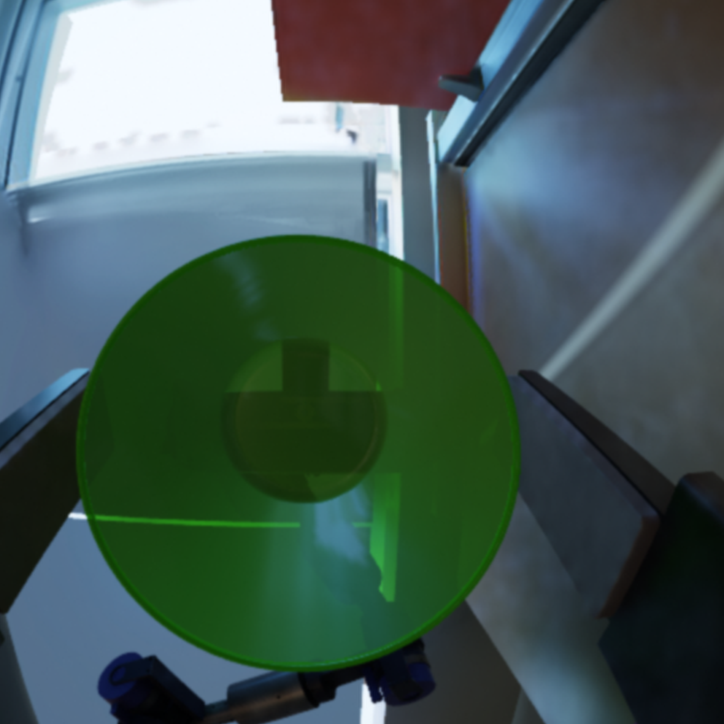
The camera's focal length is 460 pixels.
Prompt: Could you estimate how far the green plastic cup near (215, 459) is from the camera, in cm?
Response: 13.8

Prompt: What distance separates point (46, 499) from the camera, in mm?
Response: 58

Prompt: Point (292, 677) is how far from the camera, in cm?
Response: 53.7

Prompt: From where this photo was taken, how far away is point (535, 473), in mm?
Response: 74

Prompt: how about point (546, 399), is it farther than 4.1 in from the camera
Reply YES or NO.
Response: NO

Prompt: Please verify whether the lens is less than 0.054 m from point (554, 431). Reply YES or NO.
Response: NO

